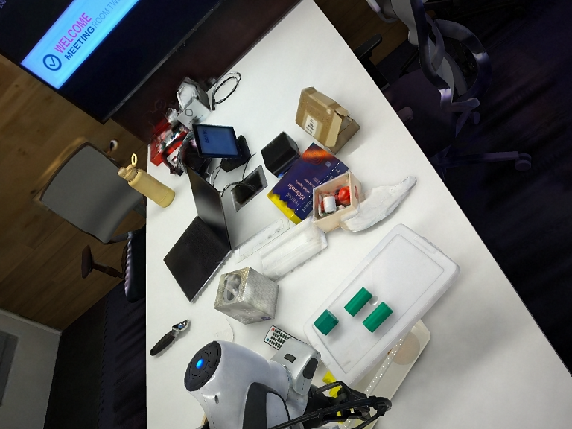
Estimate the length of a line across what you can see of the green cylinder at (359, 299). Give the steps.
Actual size: about 6.0 cm
Edge pixels: (348, 312), (368, 291)
Size in the image = sqrt((368 - 348)^2 + (312 - 291)^2) = 29 px
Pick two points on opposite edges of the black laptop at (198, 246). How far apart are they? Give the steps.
Actual size: about 40.7 cm
Edge pixels: (186, 298), (214, 187)
Size in the image = sqrt((214 - 186)^2 + (298 - 187)^2) = 114 px
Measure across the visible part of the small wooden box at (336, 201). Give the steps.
Actual size: about 15.6 cm
Edge pixels: (313, 213), (361, 190)
Size in the image = sqrt((361 - 313)^2 + (213 - 190)^2) = 53 px
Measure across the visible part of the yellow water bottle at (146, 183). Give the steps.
Actual size: about 24.8 cm
Edge pixels: (128, 166), (169, 204)
Size in the image = sqrt((169 - 128)^2 + (204 - 166)^2) = 56 px
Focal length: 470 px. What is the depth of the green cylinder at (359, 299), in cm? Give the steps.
Depth = focal length * actual size / size in the image = 470 * 6.0 / 29 = 97.2 cm
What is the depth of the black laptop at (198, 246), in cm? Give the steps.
Depth = focal length * actual size / size in the image = 470 * 40.7 / 114 = 167.8 cm
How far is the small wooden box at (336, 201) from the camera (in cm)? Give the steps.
Depth = focal length * actual size / size in the image = 470 * 15.6 / 53 = 138.3 cm
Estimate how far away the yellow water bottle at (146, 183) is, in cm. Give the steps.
Depth = focal length * actual size / size in the image = 470 * 24.8 / 56 = 208.1 cm
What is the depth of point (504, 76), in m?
2.253
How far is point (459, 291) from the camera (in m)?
1.012
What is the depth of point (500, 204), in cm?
191.7
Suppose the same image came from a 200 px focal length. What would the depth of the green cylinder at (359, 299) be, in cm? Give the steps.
Depth = focal length * actual size / size in the image = 200 * 6.0 / 29 = 41.4 cm
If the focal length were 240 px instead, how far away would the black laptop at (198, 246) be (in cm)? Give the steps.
Depth = focal length * actual size / size in the image = 240 * 40.7 / 114 = 85.7 cm
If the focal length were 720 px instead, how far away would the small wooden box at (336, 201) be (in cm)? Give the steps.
Depth = focal length * actual size / size in the image = 720 * 15.6 / 53 = 211.9 cm
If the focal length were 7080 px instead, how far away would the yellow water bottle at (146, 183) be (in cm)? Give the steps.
Depth = focal length * actual size / size in the image = 7080 * 24.8 / 56 = 3135.4 cm
